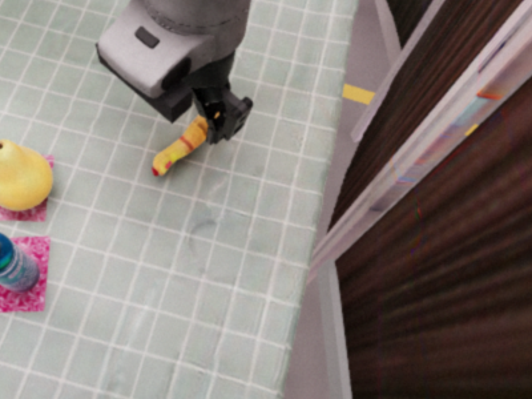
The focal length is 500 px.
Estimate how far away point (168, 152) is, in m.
0.613
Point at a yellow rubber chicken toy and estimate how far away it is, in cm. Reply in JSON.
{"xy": [189, 138], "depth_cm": 61.8}
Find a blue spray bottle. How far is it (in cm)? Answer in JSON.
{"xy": [20, 271], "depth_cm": 50.8}
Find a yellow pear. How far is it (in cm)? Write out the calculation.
Position in the image: (11, 164)
Opposite edges: (19, 144), (19, 210)
Size in the image = 210 - 144 = 66 px
Actual size ~ 7.4 cm
Distance = focal length * actual size / size in the image = 500 * 7.4 / 66 = 56.1 cm
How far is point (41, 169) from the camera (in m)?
0.571
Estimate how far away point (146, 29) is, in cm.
39.5
